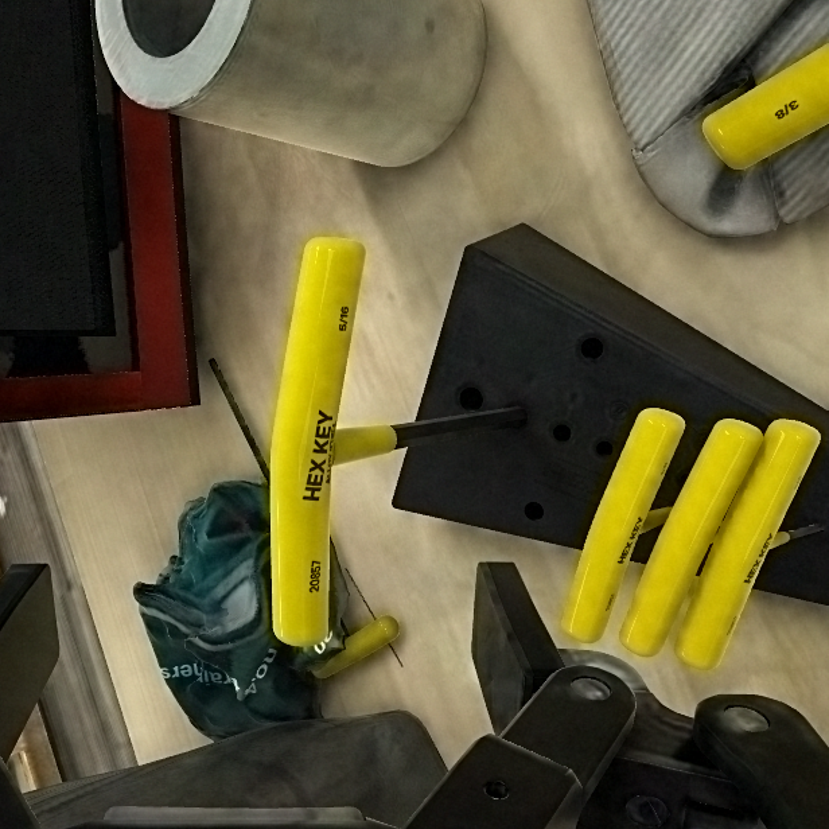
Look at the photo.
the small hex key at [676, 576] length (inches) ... 3
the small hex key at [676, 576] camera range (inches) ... 9
